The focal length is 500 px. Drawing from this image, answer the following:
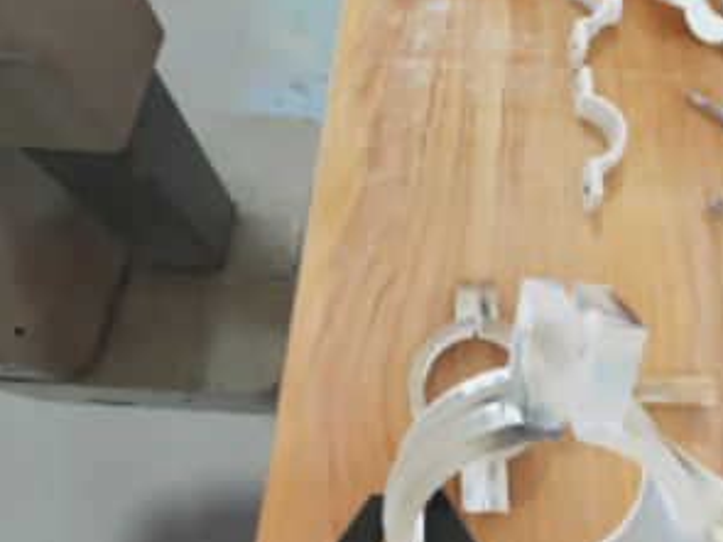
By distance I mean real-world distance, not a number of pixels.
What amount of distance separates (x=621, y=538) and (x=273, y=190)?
80.8 centimetres

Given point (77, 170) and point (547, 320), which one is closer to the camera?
point (547, 320)

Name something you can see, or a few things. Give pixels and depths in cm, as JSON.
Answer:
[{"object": "white plastic clamp", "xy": [604, 109], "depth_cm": 25.8}, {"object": "white metal clamp", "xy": [596, 342], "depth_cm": 7.4}]

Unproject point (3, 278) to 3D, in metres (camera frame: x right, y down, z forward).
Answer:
(-0.406, 0.012, 0.652)

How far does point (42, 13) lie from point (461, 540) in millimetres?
474

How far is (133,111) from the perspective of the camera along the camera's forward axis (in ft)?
1.74

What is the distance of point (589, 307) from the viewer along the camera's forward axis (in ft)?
0.26

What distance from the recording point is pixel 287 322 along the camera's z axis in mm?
761

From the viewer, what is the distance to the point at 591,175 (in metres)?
0.24

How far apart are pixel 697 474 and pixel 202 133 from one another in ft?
3.09

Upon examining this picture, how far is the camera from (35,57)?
41.4cm

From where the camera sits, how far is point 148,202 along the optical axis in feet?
2.10

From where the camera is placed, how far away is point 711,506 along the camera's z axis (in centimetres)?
8.6

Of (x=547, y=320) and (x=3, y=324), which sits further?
(x=3, y=324)

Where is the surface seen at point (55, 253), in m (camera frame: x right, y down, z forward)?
(-0.375, -0.019, 0.698)

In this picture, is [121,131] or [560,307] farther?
[121,131]

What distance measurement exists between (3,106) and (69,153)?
9.3 centimetres

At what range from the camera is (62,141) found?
0.51 meters
